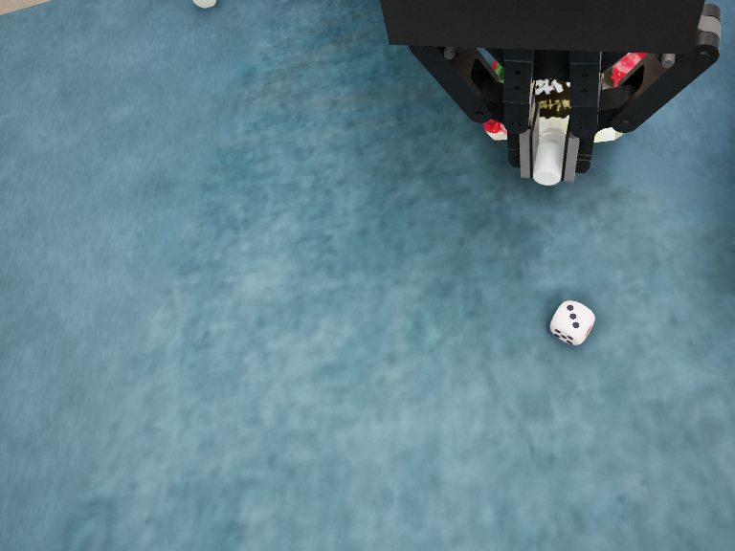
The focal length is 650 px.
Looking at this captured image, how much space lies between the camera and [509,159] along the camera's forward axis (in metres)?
0.352

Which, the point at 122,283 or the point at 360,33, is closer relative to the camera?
the point at 122,283

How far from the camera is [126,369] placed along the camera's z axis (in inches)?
15.83

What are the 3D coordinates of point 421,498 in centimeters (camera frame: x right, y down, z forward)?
(2.7, 11.3, 32.9)

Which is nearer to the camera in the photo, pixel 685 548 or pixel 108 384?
pixel 685 548

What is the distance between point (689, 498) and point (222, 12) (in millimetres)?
472

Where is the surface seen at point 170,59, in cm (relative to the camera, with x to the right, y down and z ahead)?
(-15.7, -17.2, 51.8)

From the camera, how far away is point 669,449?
313mm

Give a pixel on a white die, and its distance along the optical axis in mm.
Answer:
(578, 326), 330 mm

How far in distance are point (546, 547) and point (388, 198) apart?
0.219 meters

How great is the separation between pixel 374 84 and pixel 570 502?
0.298m

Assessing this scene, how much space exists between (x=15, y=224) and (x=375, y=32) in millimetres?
300

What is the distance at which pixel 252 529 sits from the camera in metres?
0.342

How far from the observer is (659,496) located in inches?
12.01

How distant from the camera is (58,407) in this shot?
0.402m

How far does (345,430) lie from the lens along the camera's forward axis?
353mm

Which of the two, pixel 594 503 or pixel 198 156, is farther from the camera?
pixel 198 156

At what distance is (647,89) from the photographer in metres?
0.281
